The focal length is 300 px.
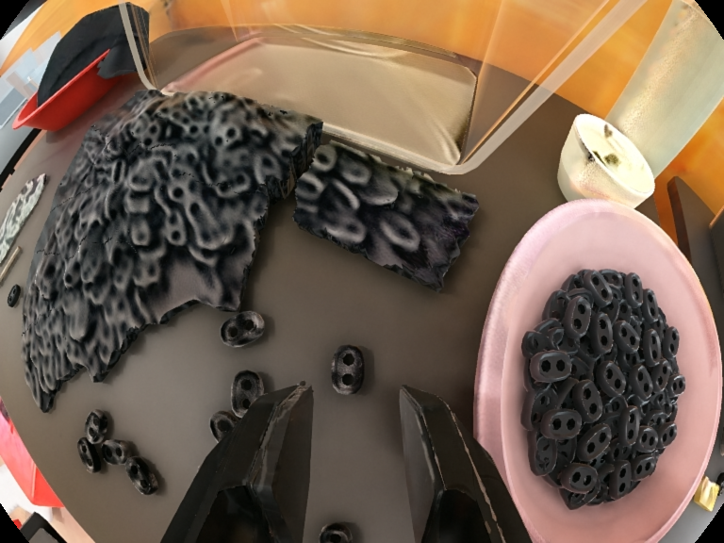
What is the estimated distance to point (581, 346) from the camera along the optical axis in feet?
0.370

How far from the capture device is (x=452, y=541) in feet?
0.109

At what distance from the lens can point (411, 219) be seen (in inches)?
5.55

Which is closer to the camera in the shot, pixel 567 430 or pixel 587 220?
pixel 567 430

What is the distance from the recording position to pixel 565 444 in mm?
95

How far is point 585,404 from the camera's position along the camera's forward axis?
0.316ft

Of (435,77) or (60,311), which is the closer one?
(60,311)

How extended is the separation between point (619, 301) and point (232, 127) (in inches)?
9.54

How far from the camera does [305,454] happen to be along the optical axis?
0.067 m

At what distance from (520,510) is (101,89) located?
1.789ft

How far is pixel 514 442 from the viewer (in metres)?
0.097

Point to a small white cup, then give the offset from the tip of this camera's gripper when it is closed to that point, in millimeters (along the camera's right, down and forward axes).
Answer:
(584, 159), offset (132, -104, 38)

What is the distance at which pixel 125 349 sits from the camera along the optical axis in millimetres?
118

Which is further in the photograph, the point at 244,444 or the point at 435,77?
the point at 435,77

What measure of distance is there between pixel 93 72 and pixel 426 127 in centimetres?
40.4

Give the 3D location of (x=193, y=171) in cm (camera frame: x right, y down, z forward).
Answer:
(-9.7, -5.8, 14.4)

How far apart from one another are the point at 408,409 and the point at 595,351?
0.108 meters

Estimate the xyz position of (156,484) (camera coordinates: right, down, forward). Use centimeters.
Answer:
(-9.9, 10.2, 9.2)
